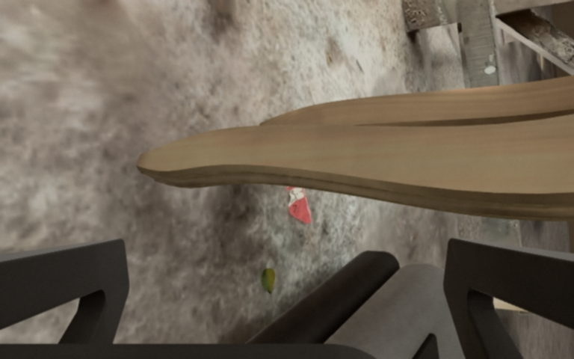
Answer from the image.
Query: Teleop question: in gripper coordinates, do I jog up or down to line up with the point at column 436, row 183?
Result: Down
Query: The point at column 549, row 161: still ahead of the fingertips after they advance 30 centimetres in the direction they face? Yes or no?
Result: No
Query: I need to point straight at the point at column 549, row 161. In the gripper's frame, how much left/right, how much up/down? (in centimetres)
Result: 13.5 centimetres right; 1.1 centimetres down
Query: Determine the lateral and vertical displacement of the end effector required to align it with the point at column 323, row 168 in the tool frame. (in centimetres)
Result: 2.5 centimetres right; 3.8 centimetres down
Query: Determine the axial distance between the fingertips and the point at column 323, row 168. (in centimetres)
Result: 20.2 centimetres
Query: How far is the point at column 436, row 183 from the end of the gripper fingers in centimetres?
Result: 17.6 centimetres
